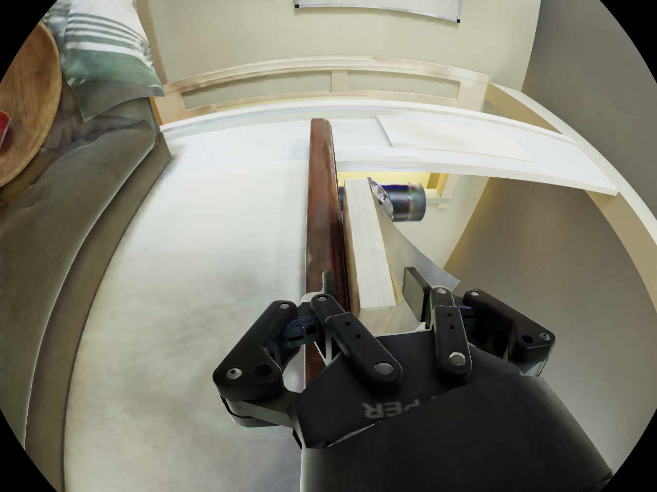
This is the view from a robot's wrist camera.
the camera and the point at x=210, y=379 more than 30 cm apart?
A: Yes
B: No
B
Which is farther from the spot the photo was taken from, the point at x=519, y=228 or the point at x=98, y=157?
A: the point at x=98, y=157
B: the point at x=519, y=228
B
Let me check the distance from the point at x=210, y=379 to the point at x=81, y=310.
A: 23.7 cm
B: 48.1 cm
A
